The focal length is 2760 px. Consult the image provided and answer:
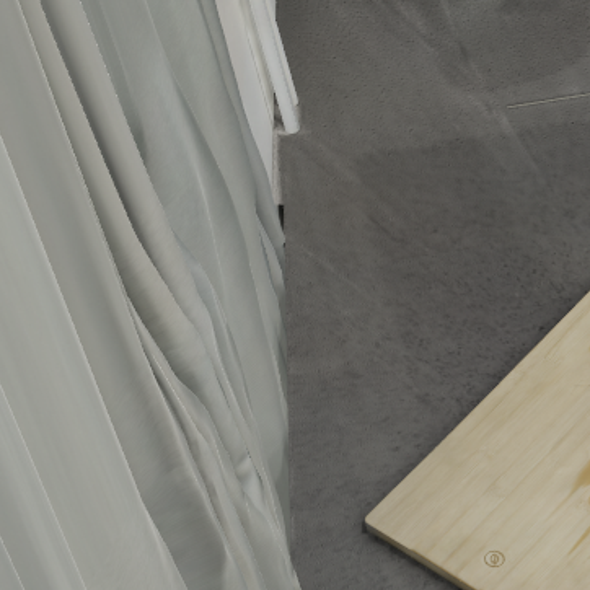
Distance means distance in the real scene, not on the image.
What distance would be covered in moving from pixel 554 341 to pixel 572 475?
6.74 inches

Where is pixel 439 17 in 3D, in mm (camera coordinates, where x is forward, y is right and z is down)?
(3171, 166, -320)

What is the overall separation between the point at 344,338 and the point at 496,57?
0.428 meters

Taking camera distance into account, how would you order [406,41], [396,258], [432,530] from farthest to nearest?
[406,41]
[396,258]
[432,530]

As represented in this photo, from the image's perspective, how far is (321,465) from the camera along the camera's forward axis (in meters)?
2.766

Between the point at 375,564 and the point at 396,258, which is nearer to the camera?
the point at 375,564

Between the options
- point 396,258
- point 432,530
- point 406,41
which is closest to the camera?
point 432,530

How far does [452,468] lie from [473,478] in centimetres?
2.5

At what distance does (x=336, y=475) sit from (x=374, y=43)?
623 millimetres

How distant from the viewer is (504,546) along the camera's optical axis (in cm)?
263.3

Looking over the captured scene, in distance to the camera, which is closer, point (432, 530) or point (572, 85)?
point (432, 530)

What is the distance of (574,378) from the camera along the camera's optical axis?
2.751 meters

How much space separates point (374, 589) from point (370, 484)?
126 millimetres

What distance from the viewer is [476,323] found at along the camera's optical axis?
9.352 ft

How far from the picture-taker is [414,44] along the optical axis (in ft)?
10.328

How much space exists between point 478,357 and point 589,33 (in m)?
0.480

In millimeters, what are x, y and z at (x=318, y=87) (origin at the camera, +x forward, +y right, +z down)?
(3132, 27, -236)

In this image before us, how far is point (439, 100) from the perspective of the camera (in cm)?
308.0

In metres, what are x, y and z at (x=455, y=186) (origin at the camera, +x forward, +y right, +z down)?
(2.986, 0.174, -0.117)

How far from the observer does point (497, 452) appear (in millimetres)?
2709

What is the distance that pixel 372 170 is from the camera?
3.027m

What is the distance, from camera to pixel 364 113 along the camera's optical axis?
3.090m

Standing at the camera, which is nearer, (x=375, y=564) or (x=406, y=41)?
(x=375, y=564)
